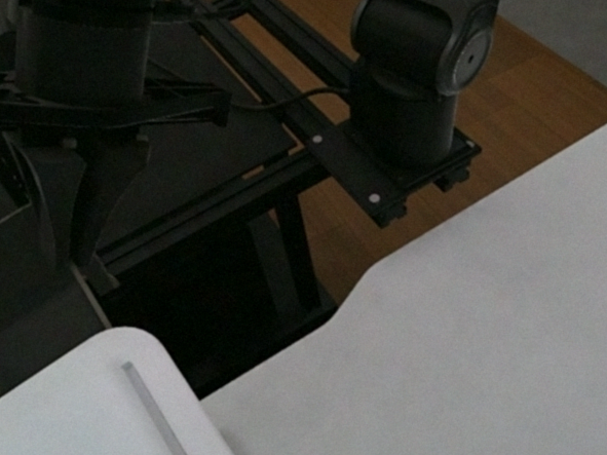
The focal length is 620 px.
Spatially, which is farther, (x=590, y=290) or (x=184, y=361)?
(x=184, y=361)

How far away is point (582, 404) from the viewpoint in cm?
51.2

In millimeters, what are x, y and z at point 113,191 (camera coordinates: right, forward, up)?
(-91, 286, 17)

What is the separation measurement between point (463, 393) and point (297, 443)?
137 millimetres

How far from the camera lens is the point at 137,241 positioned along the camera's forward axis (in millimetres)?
623

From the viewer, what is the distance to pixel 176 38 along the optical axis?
0.814 metres

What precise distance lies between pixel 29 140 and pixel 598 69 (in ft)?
5.884

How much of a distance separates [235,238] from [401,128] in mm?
443

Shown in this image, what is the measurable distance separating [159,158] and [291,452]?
341mm

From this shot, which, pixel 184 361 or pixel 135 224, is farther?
pixel 184 361

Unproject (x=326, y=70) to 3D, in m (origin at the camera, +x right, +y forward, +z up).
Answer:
(0.025, 0.702, 0.180)

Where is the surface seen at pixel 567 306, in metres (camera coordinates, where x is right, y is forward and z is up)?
(0.217, 0.559, -0.064)

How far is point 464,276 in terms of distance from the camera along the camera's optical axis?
585 millimetres

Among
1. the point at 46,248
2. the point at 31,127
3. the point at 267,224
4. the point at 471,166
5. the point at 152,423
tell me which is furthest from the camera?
the point at 471,166

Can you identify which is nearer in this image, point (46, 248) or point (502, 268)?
point (46, 248)

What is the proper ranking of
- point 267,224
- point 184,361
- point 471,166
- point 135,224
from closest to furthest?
point 135,224 → point 184,361 → point 267,224 → point 471,166

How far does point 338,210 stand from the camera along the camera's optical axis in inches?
62.10

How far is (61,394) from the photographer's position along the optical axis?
244 millimetres

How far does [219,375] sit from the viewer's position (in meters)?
1.092

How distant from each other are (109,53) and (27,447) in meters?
0.157

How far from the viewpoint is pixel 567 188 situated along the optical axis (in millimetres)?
629

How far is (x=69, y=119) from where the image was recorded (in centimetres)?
24.3

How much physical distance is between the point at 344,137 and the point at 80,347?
0.413 m
